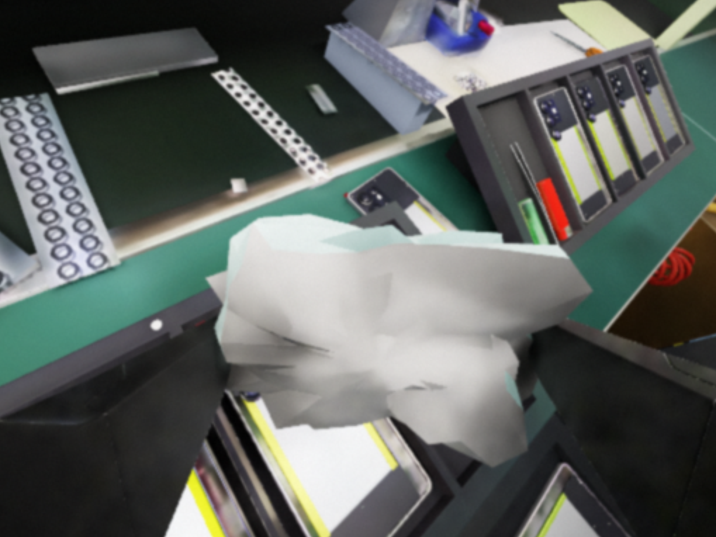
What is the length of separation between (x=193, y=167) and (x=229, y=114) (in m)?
0.086

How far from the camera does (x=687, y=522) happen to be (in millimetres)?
69

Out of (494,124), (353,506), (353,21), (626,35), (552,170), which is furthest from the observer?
(626,35)

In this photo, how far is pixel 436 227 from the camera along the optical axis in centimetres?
40.4

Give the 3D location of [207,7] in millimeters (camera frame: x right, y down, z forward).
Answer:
(-201, -350, 447)

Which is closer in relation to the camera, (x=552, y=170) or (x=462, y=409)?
(x=462, y=409)

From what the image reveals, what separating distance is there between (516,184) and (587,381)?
36.8cm

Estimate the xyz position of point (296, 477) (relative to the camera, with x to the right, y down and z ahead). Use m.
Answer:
(-0.036, 0.118, 0.224)

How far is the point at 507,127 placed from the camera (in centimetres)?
41.2

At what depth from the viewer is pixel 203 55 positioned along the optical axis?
0.394 metres

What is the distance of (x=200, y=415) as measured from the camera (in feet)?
0.286

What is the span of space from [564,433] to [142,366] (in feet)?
1.323

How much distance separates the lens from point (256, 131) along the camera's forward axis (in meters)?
0.383

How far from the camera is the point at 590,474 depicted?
1.182 ft

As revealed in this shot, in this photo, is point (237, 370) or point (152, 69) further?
point (152, 69)

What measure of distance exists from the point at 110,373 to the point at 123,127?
0.355 m

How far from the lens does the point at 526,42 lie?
2.288 ft
